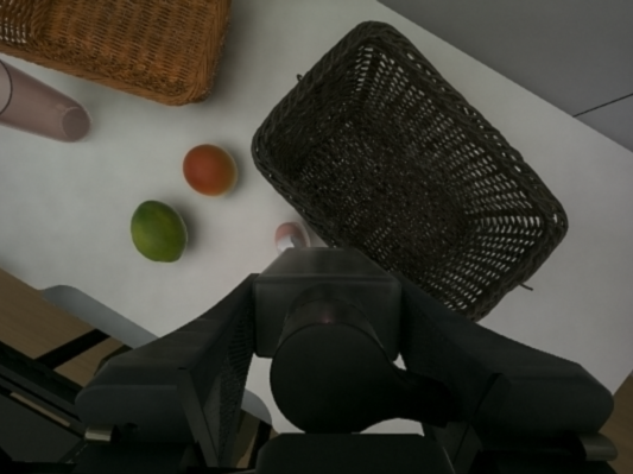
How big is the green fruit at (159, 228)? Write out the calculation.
Physical size ≈ 7.7 cm
Edges: (159, 201), (159, 261)
Size in pixels = 261 - 201 = 60 px
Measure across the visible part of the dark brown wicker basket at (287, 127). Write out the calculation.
Physical size ≈ 30.5 cm
Edges: (301, 74), (513, 289)
Size in pixels = √((513 - 301)² + (289 - 74)²) = 302 px
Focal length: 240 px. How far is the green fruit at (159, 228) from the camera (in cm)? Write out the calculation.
Distance = focal length · physical size / size in pixels = 240 · 7.7 / 60 = 30.8 cm
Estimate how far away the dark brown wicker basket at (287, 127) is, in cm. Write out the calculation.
Distance = focal length · physical size / size in pixels = 240 · 30.5 / 302 = 24.2 cm
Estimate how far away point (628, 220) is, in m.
0.326
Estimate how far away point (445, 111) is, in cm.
24.0
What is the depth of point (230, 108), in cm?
33.8
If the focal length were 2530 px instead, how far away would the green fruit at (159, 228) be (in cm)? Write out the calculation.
Distance = focal length · physical size / size in pixels = 2530 · 7.7 / 60 = 324.7 cm
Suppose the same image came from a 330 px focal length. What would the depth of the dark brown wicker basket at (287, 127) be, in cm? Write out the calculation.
Distance = focal length · physical size / size in pixels = 330 · 30.5 / 302 = 33.3 cm
